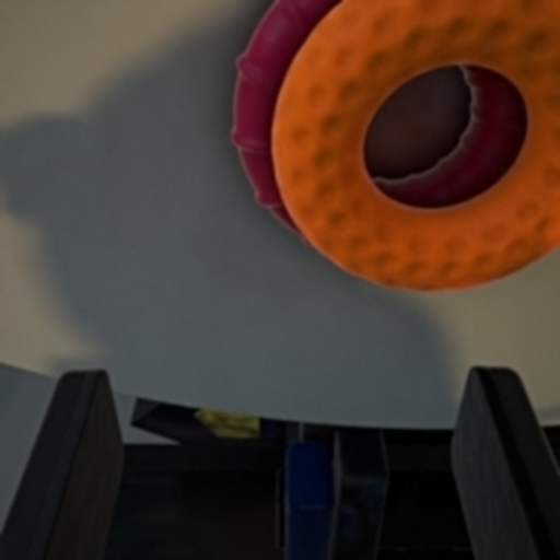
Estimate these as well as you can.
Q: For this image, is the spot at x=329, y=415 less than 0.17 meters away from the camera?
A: No.
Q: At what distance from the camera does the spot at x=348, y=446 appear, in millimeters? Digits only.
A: 331
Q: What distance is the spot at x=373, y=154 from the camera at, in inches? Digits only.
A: 8.2
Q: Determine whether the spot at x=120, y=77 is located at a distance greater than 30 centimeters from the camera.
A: No.
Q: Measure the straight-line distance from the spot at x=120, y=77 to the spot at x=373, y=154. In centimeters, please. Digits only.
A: 8.0
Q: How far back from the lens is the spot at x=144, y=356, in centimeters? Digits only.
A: 25.9
